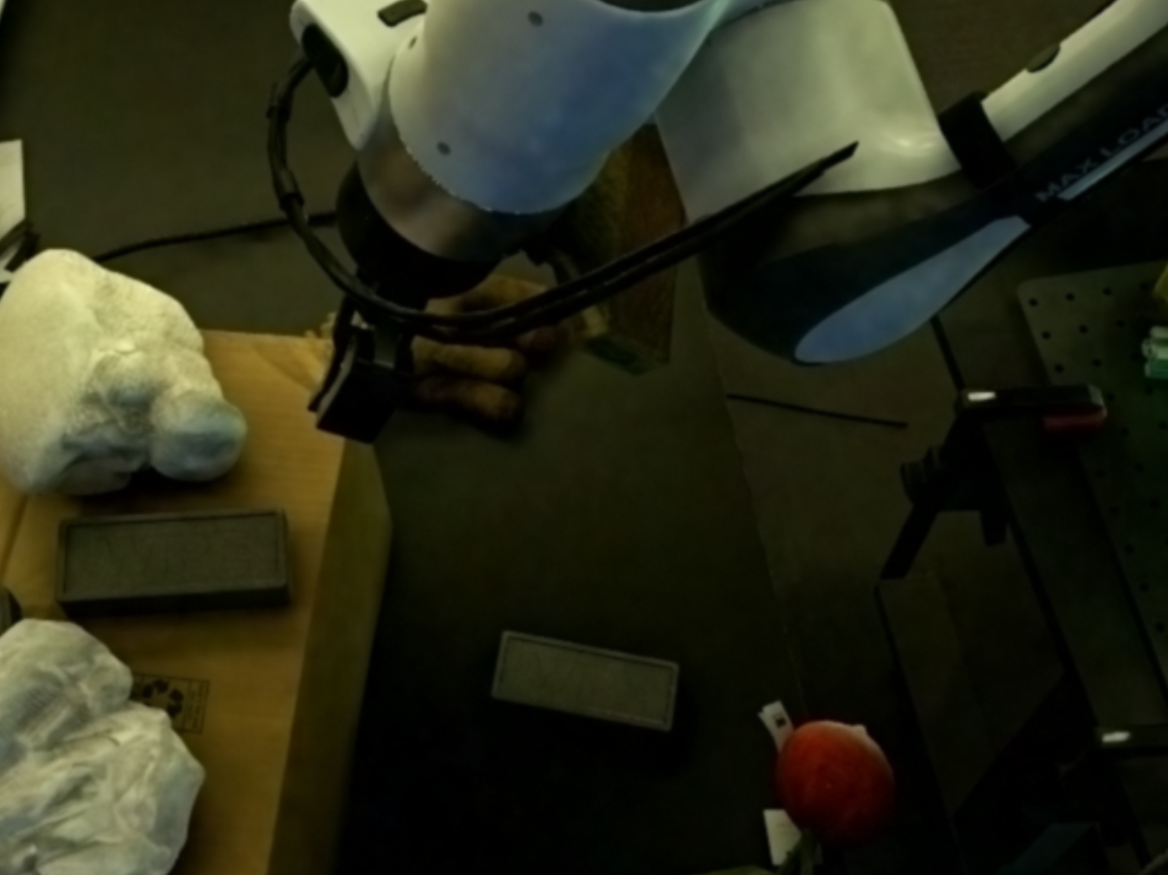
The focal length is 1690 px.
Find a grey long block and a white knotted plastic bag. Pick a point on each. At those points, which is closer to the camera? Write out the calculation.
Grey long block: pixel (584, 692), depth ≈ 115.5 cm
White knotted plastic bag: pixel (23, 842), depth ≈ 82.6 cm
Compare the depths: 82.6 < 115.5
Answer: white knotted plastic bag
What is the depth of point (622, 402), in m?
1.308
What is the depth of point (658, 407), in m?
1.306
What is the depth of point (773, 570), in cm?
201.2
